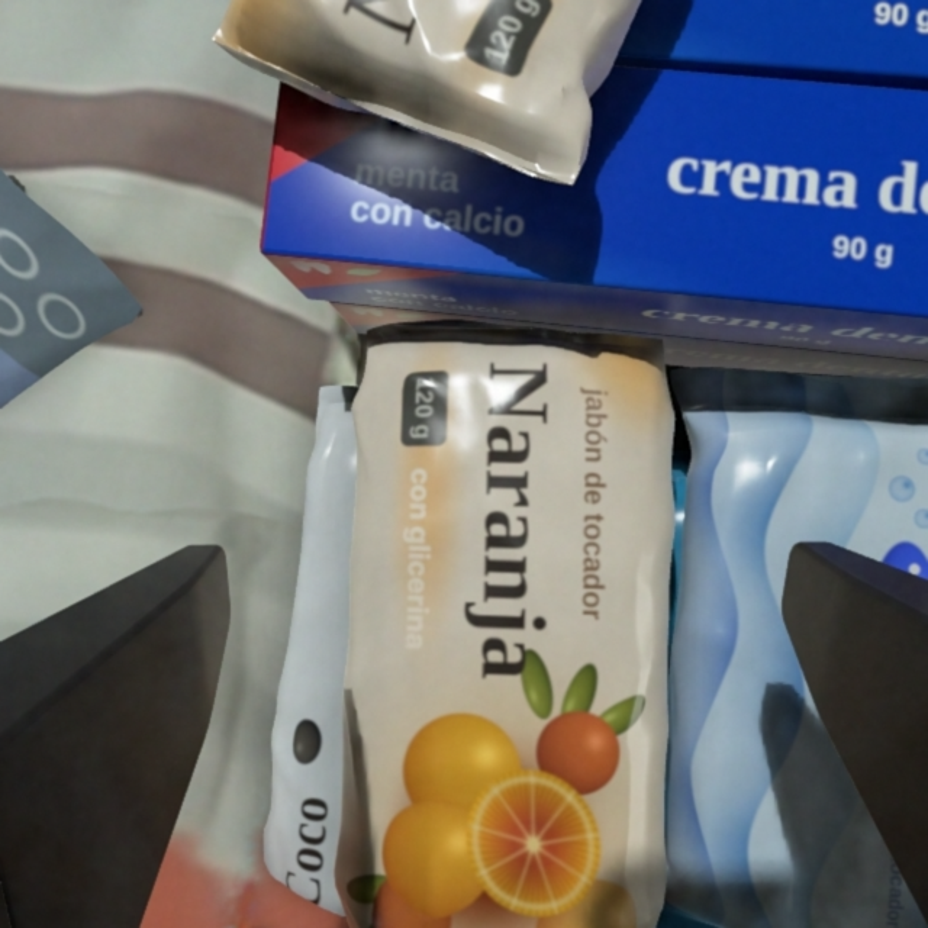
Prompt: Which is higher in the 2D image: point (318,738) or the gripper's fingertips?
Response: The gripper's fingertips.

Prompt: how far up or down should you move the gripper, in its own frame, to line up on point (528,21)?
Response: Up by 6.5 centimetres.

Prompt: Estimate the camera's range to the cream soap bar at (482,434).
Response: 15.3 centimetres.

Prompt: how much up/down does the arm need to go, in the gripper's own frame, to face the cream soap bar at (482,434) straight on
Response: Up by 0.3 centimetres.

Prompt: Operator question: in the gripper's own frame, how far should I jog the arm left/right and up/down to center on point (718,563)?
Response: Right by 4.2 centimetres, then down by 2.2 centimetres.

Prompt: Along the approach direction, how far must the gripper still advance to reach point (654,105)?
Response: 5.2 centimetres.

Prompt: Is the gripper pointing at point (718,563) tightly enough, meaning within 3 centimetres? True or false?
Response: False.

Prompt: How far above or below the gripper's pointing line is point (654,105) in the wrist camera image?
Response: Up by 5.5 centimetres.

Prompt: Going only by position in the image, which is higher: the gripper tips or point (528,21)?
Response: Point (528,21).

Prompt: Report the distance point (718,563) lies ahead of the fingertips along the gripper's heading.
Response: 4.5 centimetres.

